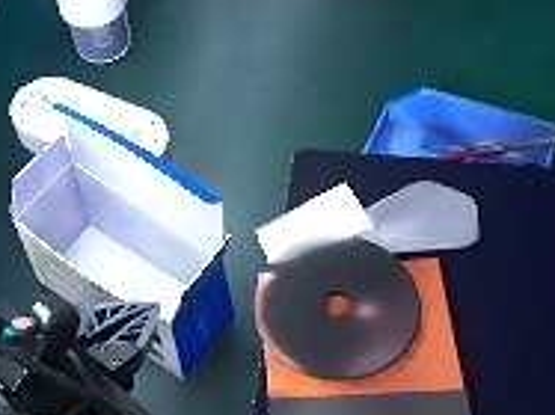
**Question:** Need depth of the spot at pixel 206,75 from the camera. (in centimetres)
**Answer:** 102.9 centimeters

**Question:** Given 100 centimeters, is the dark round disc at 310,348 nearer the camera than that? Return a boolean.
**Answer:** true

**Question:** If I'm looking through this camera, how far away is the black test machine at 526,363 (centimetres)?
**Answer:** 67.8 centimeters

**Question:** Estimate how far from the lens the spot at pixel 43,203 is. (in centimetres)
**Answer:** 84.5 centimeters

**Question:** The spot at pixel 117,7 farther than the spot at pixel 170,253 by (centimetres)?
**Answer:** 13.3 centimeters

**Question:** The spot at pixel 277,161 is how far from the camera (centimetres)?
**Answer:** 96.5 centimeters

